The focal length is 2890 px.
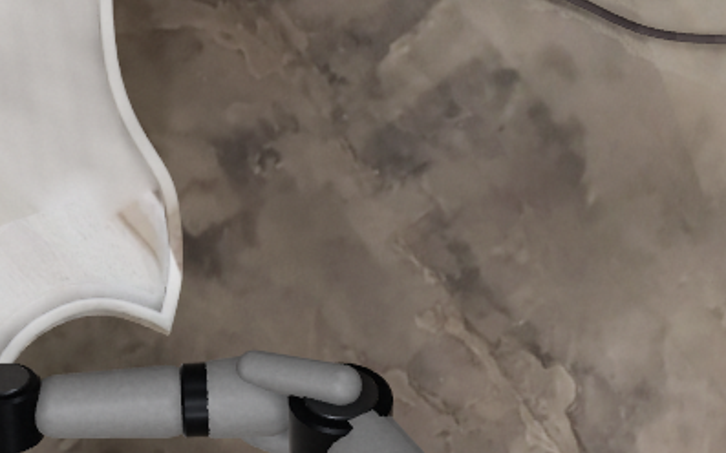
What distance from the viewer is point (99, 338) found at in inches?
141.08

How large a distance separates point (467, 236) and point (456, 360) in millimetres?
161

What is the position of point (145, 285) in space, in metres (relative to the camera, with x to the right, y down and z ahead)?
(-0.208, 0.057, 2.751)

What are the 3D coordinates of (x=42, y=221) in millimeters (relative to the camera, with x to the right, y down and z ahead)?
(-305, -4, 2746)

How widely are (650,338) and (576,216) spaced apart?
18.2cm

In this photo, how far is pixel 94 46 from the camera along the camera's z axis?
109.56 inches

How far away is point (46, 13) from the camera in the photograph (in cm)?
278.1

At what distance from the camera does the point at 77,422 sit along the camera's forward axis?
242.0 cm

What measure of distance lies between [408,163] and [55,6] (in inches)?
38.69

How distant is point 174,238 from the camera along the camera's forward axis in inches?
108.11

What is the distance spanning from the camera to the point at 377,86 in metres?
3.702

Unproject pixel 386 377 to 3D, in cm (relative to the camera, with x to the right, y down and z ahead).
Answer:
(3.0, 19.0, 363.6)

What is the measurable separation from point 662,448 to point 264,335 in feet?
1.735

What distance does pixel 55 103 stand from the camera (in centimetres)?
276.8

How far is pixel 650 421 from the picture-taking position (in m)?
3.682

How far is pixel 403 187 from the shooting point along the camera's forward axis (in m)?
3.684
